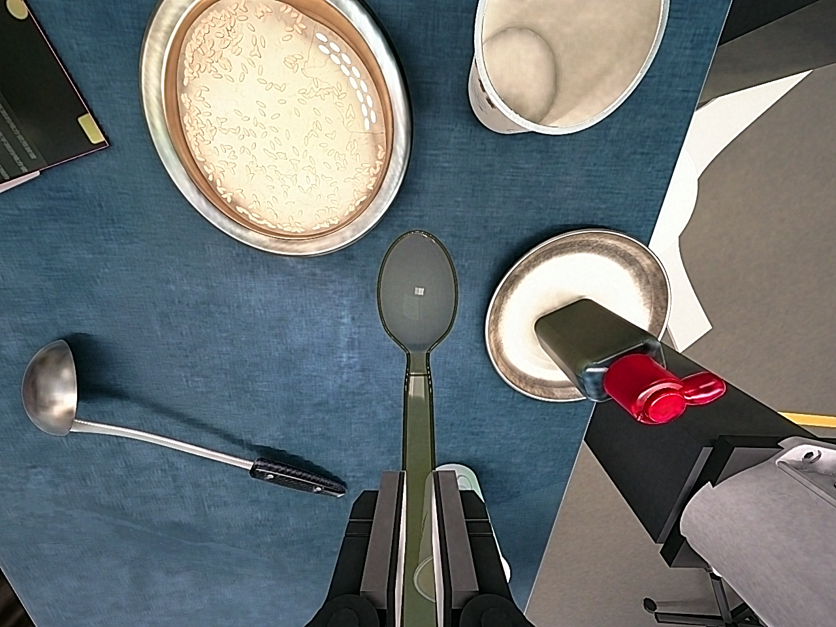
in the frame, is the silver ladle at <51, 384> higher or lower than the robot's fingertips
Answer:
The silver ladle at <51, 384> is higher in the frame.
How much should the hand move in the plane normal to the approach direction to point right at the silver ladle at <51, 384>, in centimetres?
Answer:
It's 24.7 cm to the left and 1.2 cm down in the gripper's frame.
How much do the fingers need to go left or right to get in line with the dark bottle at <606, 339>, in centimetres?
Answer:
Approximately 11.0 cm to the right.
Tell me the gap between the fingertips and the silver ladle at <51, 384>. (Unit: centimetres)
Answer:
27.6 cm away.
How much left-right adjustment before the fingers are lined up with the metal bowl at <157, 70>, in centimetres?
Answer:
Should be 12.7 cm to the left.
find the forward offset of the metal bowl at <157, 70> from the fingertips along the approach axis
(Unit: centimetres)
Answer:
9.4 cm along the approach axis.
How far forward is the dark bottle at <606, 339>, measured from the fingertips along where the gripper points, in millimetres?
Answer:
Estimated 102 mm.
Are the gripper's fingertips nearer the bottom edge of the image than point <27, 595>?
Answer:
No.
